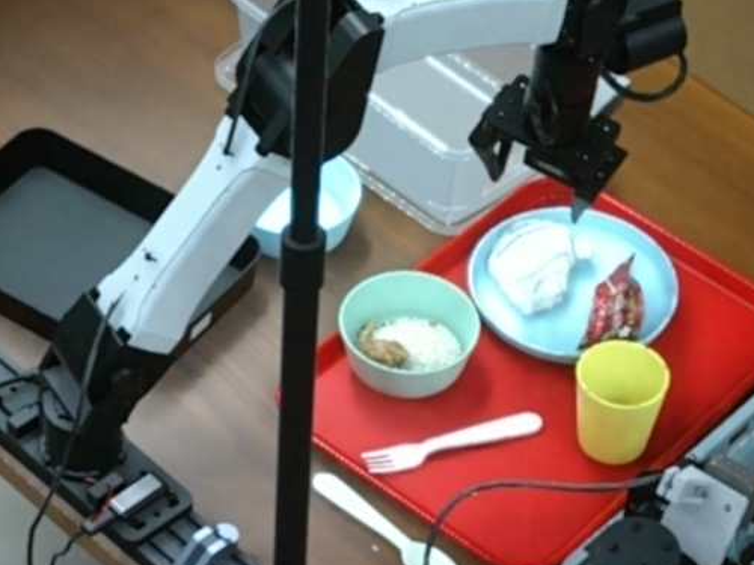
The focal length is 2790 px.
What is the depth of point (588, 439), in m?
2.33
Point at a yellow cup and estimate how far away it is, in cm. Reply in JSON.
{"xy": [625, 416], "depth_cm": 228.5}
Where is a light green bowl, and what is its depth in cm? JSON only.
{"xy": [382, 293], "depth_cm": 242.0}
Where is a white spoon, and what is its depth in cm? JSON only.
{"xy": [416, 561], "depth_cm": 225.2}
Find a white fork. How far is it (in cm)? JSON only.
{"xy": [492, 431], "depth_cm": 234.9}
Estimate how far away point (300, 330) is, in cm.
185.7
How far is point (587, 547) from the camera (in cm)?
215.8
